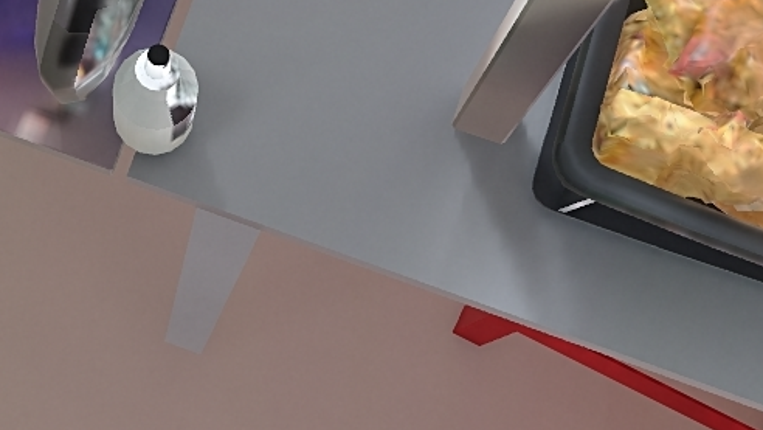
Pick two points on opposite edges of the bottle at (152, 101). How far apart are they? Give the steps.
Physical span ≈ 4.4 cm
Edges: (113, 99), (195, 104)
Span in pixels = sqrt((195 - 113)^2 + (104 - 99)^2) = 82 px
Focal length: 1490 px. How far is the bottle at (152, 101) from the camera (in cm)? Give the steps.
Depth = focal length * physical span / span in pixels = 1490 * 4.4 / 82 = 80.0 cm
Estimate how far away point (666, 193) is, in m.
0.764
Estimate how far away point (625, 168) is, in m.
0.791
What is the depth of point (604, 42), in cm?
77.8
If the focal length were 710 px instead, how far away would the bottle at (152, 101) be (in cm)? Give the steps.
Depth = focal length * physical span / span in pixels = 710 * 4.4 / 82 = 38.1 cm
